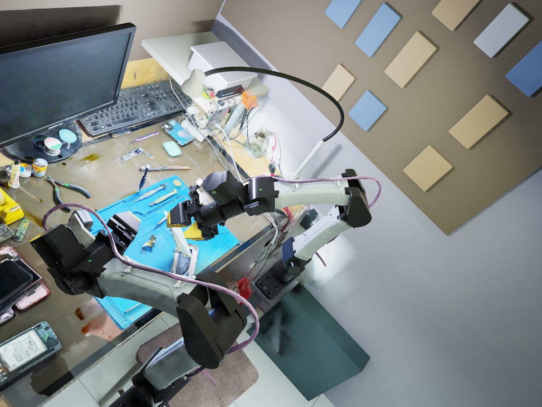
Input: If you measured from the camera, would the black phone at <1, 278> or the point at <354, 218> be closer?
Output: the black phone at <1, 278>
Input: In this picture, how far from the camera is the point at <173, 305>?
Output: approx. 0.686 m
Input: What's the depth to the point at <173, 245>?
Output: approx. 1.249 m
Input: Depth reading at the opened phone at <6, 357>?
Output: approx. 0.871 m
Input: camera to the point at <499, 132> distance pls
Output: approx. 1.209 m
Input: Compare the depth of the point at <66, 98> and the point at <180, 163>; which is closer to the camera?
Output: the point at <66, 98>
